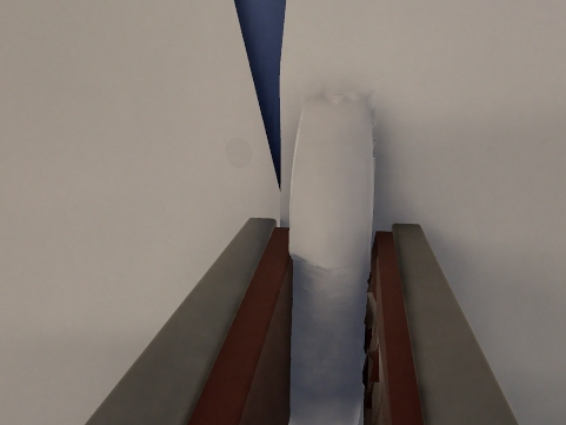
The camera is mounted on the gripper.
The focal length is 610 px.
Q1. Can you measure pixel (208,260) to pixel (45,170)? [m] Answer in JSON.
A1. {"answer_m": 0.040}

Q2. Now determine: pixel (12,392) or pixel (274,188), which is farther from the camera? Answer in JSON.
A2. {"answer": "pixel (12,392)"}

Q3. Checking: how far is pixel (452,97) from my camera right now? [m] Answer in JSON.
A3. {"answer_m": 0.072}

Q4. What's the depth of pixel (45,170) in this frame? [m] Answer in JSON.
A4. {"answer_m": 0.125}

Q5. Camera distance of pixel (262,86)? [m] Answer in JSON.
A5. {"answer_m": 0.104}

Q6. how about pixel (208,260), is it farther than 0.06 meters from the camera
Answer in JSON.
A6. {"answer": true}

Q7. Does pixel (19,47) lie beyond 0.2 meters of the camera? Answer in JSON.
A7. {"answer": false}

